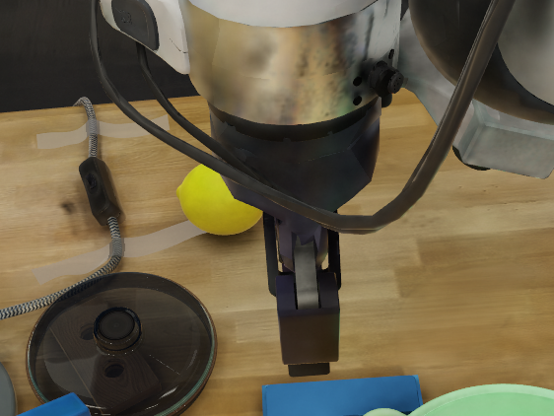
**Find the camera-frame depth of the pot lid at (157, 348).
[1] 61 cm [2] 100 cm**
1

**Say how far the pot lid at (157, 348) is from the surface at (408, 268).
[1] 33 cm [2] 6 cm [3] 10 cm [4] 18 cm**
4

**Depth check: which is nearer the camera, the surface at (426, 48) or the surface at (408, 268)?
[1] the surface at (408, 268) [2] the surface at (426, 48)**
2

